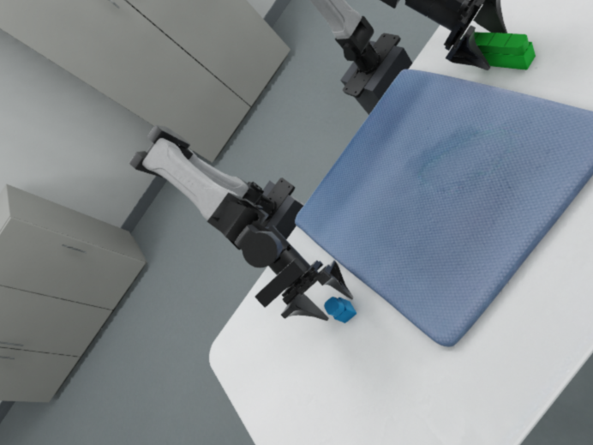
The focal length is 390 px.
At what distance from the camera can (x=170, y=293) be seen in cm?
244.6

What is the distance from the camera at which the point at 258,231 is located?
2.184ft

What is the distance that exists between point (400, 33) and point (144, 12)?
1.32 metres

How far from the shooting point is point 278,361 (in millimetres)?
836

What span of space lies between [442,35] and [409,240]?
0.51 m

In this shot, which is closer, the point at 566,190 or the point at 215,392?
the point at 566,190

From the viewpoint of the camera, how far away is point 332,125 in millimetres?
2127

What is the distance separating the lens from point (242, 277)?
6.928 ft

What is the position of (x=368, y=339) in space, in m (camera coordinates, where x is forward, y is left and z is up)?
(0.728, -0.135, -0.218)

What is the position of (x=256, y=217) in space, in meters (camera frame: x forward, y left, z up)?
(0.714, 0.072, 0.009)

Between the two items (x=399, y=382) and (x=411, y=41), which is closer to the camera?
(x=399, y=382)

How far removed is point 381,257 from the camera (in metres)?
0.75

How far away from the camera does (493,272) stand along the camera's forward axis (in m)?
0.62

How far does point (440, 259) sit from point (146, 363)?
2142mm

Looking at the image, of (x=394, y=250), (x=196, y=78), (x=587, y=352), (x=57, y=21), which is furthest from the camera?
(x=196, y=78)

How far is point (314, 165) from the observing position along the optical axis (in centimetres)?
209.5

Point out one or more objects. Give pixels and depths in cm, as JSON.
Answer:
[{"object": "blue mat", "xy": [403, 182], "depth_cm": 78.5}, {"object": "blue block", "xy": [339, 310], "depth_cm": 73.2}]

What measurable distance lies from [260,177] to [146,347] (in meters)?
1.23
